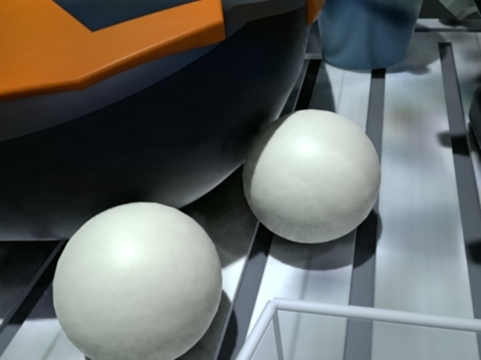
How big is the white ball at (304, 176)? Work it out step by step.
True size ≈ 5.5 cm
Endpoints: (242, 176), (380, 176)
Size in pixels = 380 - 242 = 138 px
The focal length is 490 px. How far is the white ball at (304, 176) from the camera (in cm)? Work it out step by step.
Distance = focal length · true size / size in pixels = 490 · 5.5 / 138 = 19.5 cm
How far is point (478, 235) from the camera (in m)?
0.216
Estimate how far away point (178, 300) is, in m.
0.149
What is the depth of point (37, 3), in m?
0.162
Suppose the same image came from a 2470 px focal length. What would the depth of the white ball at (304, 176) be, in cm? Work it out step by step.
Distance = focal length · true size / size in pixels = 2470 · 5.5 / 138 = 98.4 cm
